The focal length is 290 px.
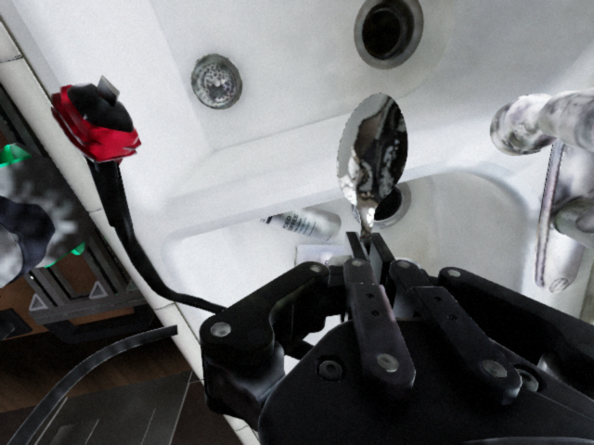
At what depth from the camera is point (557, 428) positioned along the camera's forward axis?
0.063 m

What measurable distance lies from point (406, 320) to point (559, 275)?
0.422 metres

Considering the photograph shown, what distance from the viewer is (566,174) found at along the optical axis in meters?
0.315

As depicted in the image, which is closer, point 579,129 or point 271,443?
point 271,443

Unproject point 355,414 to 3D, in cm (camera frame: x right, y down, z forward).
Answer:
(1.3, 4.3, 6.4)

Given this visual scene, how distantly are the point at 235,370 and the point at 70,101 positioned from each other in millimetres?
77

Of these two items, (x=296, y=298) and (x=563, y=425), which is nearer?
(x=563, y=425)

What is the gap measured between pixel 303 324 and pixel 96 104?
10.0 cm

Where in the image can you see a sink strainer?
(220, 90)

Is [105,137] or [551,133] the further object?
[551,133]

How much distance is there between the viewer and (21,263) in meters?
0.348

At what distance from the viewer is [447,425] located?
0.205 ft

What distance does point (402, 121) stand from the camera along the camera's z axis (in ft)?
0.441

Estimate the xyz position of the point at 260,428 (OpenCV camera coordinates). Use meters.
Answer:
(-0.008, 0.045, 0.063)

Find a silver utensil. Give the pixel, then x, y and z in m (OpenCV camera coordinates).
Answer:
(369, 127), at (0.035, -0.046, 0.139)

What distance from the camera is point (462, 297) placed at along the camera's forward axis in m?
0.115

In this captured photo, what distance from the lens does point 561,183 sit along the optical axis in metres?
0.320

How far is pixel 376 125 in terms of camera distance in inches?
5.46

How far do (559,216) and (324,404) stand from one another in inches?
15.99
